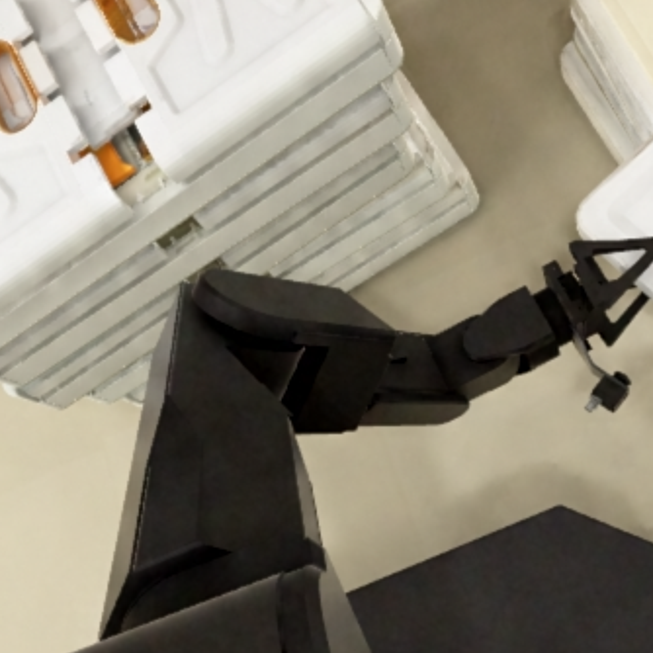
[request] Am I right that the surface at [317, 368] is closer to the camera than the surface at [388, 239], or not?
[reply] Yes
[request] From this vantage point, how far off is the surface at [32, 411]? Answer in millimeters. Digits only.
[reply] 1214
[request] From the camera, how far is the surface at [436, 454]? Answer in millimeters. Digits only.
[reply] 992
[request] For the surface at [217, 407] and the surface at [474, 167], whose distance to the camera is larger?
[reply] surface at [474, 167]
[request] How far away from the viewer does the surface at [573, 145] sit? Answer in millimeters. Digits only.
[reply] 1050
